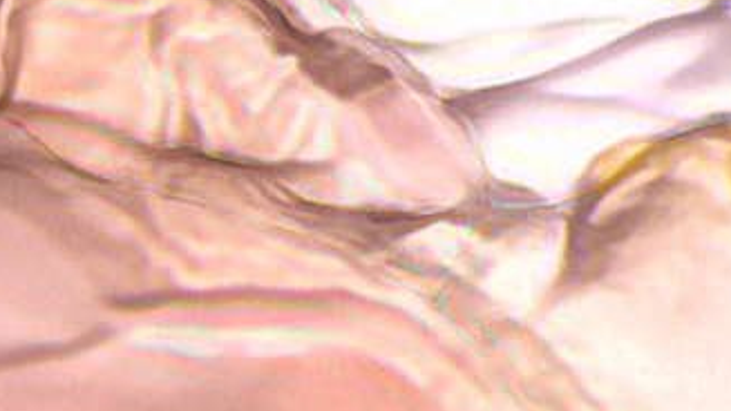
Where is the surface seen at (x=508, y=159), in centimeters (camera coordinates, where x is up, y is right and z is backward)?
(1.1, 3.3, -20.7)

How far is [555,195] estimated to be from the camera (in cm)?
20.4

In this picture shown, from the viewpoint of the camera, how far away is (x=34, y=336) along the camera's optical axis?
164 mm

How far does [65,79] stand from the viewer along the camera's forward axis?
0.197 metres

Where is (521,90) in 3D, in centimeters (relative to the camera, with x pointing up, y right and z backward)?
(2.7, 3.7, -21.4)

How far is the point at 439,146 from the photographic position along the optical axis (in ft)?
0.653

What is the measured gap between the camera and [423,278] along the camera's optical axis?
0.579 ft

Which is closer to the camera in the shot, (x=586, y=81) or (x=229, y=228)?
(x=229, y=228)

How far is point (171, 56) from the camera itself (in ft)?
0.641

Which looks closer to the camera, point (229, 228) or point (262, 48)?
point (229, 228)

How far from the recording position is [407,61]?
215mm

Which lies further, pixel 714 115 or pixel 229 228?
pixel 714 115

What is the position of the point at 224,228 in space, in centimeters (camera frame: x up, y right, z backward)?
(-0.5, -2.7, -17.3)

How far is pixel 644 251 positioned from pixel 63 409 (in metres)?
0.120

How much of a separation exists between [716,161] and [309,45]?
0.095 meters

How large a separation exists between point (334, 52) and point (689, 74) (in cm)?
8.3

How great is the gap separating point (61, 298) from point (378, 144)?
2.84 inches

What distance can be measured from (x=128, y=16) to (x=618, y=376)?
12.9cm

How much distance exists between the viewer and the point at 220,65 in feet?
0.642

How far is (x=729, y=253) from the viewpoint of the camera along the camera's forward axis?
190 millimetres

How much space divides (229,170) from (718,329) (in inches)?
4.27
